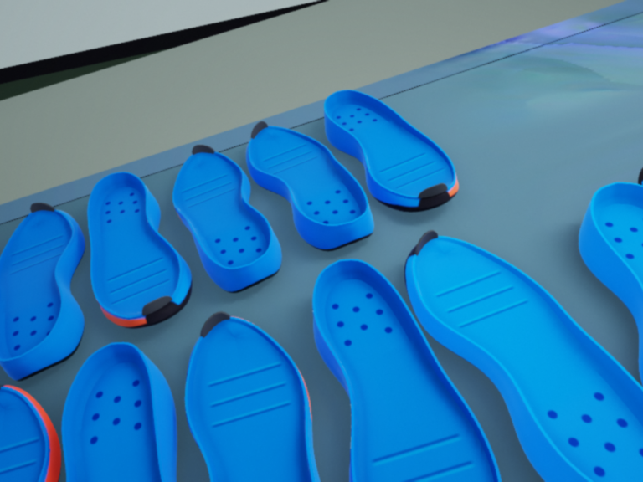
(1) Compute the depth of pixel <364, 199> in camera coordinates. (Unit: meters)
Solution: 0.464 m
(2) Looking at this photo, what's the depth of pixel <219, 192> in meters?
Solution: 0.544 m
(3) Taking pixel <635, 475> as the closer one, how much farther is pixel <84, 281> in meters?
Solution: 0.212 m
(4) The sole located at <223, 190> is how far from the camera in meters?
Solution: 0.545 m
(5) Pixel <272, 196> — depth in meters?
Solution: 0.549 m
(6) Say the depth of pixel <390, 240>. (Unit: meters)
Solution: 0.470 m
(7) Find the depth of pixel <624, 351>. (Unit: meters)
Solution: 0.357 m
